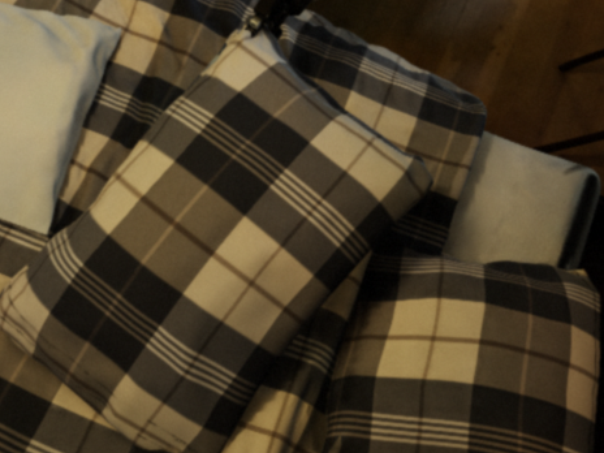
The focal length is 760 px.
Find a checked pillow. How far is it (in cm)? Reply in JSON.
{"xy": [190, 251], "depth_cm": 116.7}
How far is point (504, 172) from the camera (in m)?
1.603
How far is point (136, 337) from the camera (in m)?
1.176
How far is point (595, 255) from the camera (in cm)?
186.7
